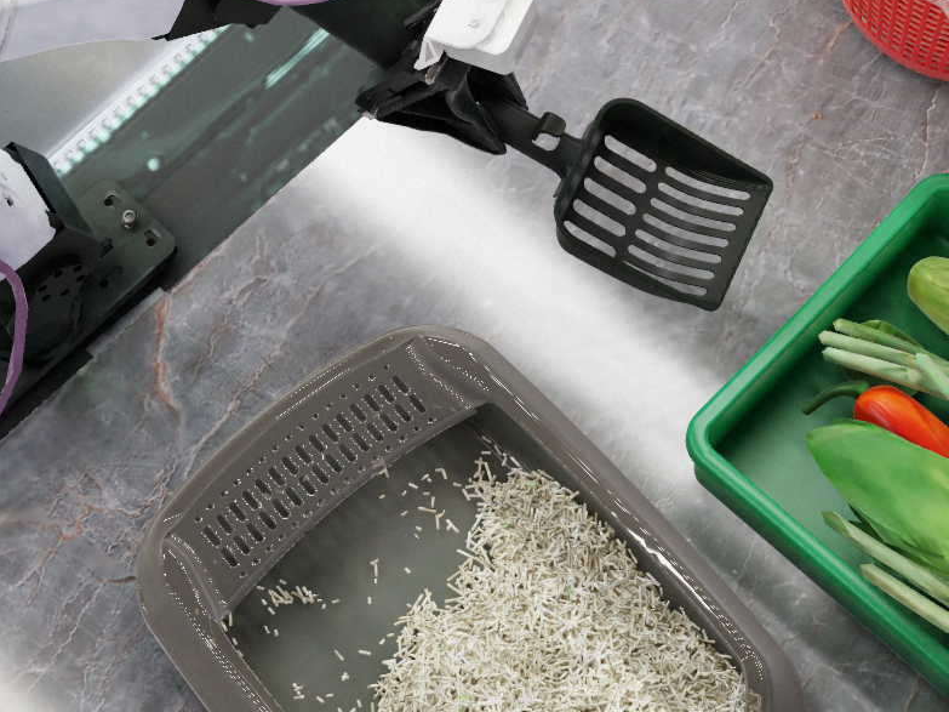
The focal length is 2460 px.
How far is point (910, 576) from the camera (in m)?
1.368
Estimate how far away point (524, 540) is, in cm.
145.9
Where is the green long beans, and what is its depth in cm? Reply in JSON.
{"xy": [879, 353], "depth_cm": 145.4}
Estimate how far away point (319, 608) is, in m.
1.458
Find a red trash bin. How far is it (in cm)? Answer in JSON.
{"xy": [936, 72], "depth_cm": 155.7}
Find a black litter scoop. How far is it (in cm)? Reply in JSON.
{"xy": [731, 172], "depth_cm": 145.7}
